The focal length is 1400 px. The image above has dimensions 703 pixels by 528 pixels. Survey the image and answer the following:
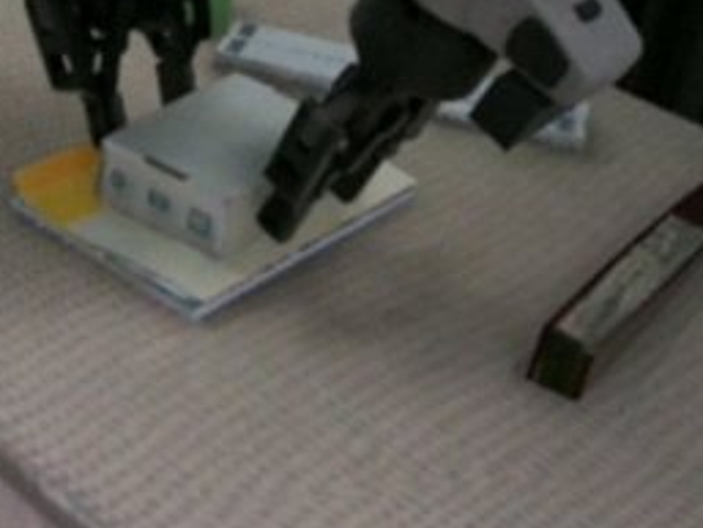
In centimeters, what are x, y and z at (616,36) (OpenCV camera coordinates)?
(12.1, -10.4, 66.6)

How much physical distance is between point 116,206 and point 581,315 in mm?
261

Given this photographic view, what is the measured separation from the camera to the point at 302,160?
2.290 ft

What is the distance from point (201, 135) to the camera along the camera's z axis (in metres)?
0.796

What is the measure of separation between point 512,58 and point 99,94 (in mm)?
257

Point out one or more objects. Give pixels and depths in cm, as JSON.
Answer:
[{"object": "dark red folded fan", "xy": [584, 332], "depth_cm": 73.1}, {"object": "white cardboard box", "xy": [198, 149], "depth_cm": 78.2}]

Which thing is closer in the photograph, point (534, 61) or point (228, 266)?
point (534, 61)

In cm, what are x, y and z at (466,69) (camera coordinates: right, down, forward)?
(5.4, -9.3, 68.4)

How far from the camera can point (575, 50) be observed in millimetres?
639

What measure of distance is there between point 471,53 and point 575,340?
0.156 m

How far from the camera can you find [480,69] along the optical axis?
0.690m

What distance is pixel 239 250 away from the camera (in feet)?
2.527

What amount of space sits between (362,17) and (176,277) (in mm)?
167

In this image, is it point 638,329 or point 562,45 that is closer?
point 562,45

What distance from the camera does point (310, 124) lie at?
26.90 inches

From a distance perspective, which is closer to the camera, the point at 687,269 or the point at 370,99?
the point at 370,99

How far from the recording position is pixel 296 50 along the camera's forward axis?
0.994 meters

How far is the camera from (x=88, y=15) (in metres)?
0.791
